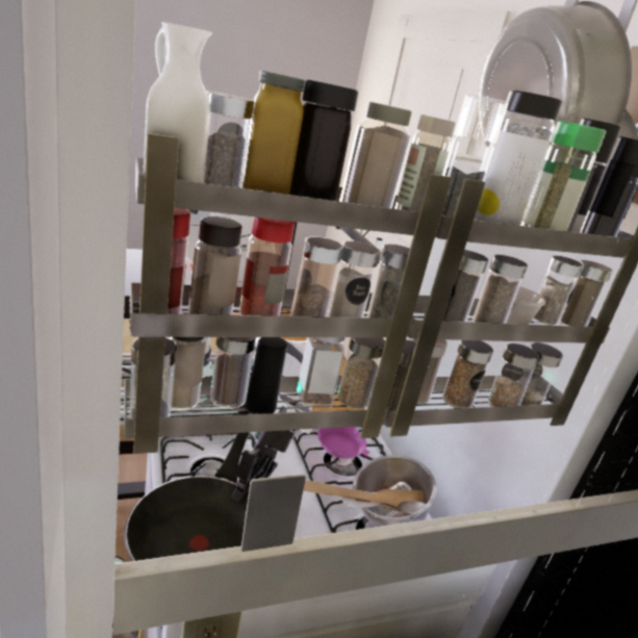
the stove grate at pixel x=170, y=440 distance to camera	1.231 m
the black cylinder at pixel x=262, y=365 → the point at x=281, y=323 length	0.070 m
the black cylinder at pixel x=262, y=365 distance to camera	0.596 m
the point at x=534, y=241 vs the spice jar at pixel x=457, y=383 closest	the point at x=534, y=241
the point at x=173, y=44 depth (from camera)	0.429 m
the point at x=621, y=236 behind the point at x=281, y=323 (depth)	0.157 m
